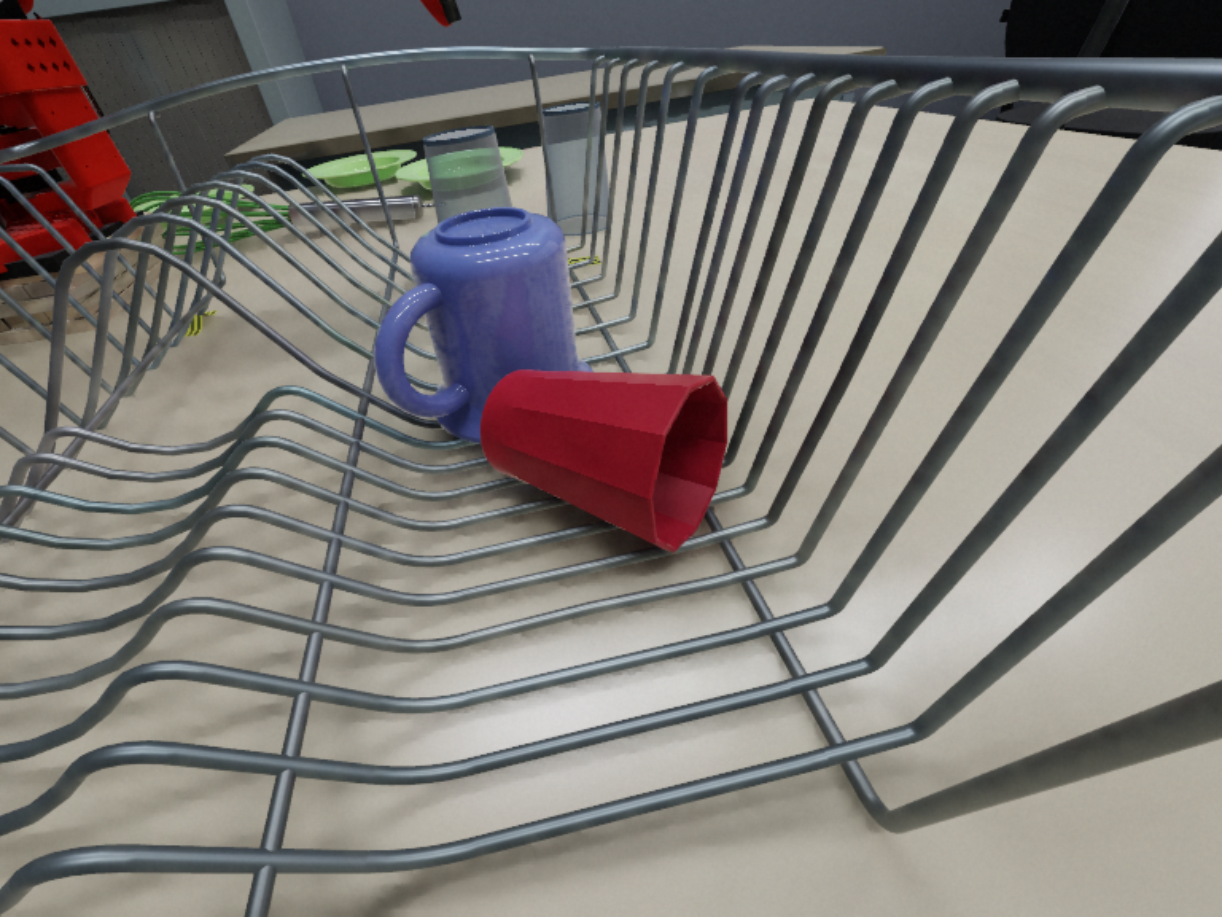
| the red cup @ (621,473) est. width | 0.035 metres. |
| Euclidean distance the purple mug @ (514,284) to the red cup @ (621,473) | 0.066 metres. |
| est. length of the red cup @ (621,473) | 0.063 metres. |
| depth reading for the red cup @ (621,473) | 0.106 metres. |
